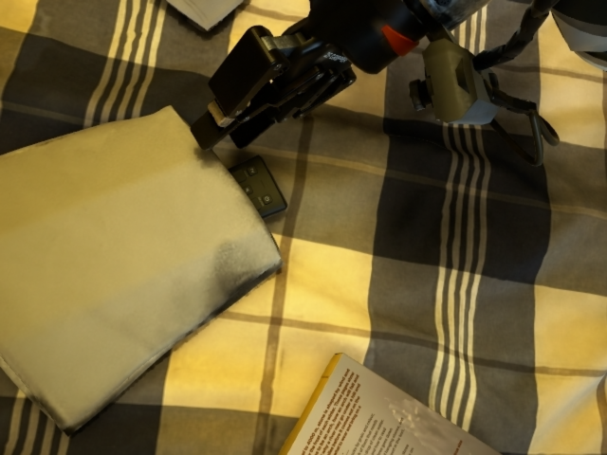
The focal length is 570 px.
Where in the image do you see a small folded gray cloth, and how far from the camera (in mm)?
[136,270], 409 mm

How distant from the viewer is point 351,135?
0.511m

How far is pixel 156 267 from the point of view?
1.359 feet

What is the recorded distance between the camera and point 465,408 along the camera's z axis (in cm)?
48.1

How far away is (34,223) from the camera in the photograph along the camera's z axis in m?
0.397

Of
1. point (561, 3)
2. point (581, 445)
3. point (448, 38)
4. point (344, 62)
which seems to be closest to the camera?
point (561, 3)

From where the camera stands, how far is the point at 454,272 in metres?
0.508

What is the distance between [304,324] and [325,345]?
0.024 meters

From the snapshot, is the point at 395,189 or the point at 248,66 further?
the point at 395,189

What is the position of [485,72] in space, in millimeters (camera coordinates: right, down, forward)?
(115, -98, 361)

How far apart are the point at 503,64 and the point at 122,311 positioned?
44.0 cm

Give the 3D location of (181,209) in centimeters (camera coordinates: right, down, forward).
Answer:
(-9.1, -1.3, 42.7)

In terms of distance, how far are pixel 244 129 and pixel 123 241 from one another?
0.127 metres

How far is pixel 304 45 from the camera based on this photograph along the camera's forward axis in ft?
1.159

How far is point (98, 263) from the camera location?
0.402 meters

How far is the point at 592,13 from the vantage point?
21.9 centimetres

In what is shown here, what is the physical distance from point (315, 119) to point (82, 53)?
20.6cm

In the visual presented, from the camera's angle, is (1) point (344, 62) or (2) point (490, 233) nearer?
(1) point (344, 62)
